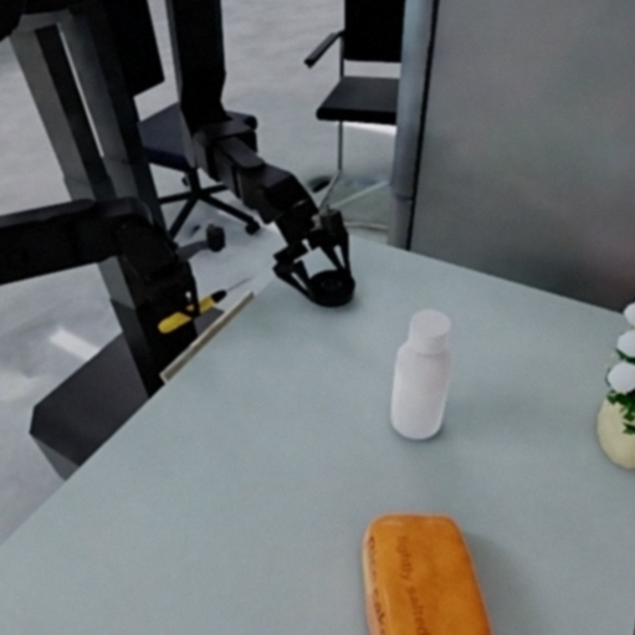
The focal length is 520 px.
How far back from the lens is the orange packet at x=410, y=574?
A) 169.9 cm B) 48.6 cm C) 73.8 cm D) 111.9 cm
B)
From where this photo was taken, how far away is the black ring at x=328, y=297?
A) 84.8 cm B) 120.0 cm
A)
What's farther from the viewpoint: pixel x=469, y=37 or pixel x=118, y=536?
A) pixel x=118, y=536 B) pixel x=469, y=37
B)
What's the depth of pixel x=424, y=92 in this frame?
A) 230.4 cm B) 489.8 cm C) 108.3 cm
C)
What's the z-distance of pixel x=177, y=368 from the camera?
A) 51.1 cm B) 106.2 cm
B)
